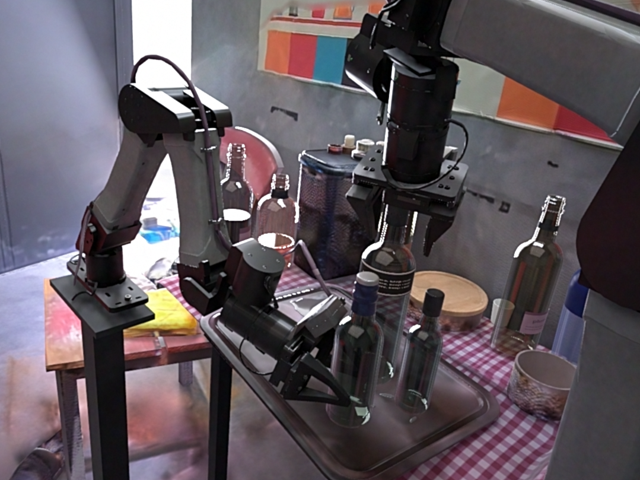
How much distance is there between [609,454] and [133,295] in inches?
29.02

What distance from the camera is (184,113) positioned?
620 mm

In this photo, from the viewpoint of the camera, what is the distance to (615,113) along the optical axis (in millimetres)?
280

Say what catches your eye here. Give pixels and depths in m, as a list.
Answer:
- small bottle [430, 342]: 0.663 m
- grey shoe [29, 475]: 1.284 m

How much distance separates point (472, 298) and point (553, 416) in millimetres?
272

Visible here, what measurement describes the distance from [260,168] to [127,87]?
62.5cm

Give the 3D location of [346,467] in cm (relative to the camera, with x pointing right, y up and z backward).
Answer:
(3.1, -27.0, -61.1)

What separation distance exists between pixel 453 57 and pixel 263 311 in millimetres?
399

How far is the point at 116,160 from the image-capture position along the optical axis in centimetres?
74.7

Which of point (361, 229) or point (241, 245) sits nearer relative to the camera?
point (241, 245)

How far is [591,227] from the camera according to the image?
0.281 metres

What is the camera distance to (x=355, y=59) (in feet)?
1.635

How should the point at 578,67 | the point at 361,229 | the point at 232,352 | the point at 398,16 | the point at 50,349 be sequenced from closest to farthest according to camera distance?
1. the point at 578,67
2. the point at 398,16
3. the point at 232,352
4. the point at 361,229
5. the point at 50,349

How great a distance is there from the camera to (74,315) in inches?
51.38

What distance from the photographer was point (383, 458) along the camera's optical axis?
0.631 meters

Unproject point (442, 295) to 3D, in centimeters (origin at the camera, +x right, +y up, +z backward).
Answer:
(15.5, -7.0, -65.2)

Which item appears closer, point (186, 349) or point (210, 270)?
point (210, 270)

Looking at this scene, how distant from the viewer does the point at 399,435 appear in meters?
0.671
